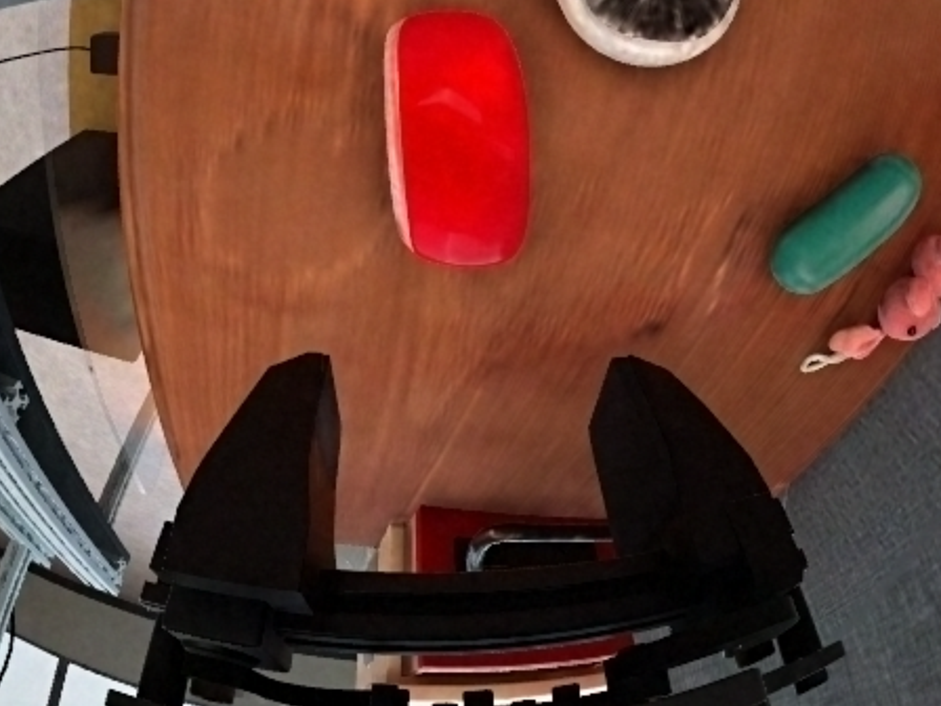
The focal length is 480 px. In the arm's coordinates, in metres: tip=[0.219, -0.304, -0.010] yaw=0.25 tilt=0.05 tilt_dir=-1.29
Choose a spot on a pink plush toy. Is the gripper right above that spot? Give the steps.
Pink plush toy: pixel (912, 318)
Where the gripper would land: (455, 240)
Gap right in the image ≈ 0.206 m
Gap up in the image ≈ -0.017 m
Image right, in the arm's axes = (cos(yaw), sin(yaw)) = (cos(0.25), sin(0.25)) = (0.969, 0.247)
Image up, in the arm's axes = (-sin(yaw), cos(yaw)) = (-0.247, 0.969)
Move = gap right × image right + gap up × image up = 0.206 × (0.969, 0.247) + (-0.017) × (-0.247, 0.969) = (0.204, 0.034) m
New position = tip + move = (0.219, -0.304) + (0.204, 0.034) = (0.423, -0.270) m
Length of the move = √(0.204² + 0.034²) = 0.207 m
Lined up (within 0.02 m)? 0.207 ≥ 0.02, so no
